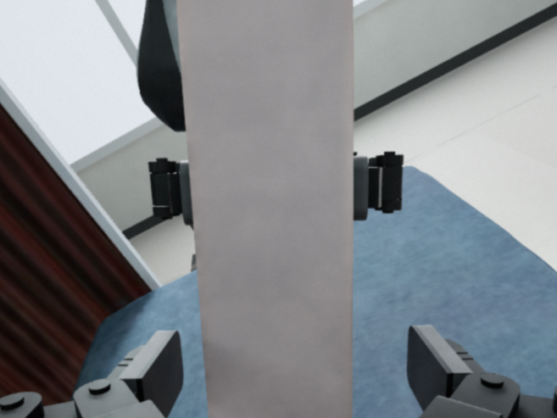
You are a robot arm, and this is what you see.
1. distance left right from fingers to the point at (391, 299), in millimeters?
Right: 130 millimeters.
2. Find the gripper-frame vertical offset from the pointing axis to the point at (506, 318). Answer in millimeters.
Down: 97 millimeters.
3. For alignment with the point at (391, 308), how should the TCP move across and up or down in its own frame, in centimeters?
Right: 12.7 centimeters and down: 11.6 centimeters.
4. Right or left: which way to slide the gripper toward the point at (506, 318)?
Right.
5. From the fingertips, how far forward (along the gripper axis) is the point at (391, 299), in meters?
0.402 meters.
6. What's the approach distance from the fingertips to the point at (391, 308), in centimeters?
38.8 centimeters.
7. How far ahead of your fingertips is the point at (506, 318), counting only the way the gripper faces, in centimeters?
30.4 centimeters.
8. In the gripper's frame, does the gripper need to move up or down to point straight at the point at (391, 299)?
Down.
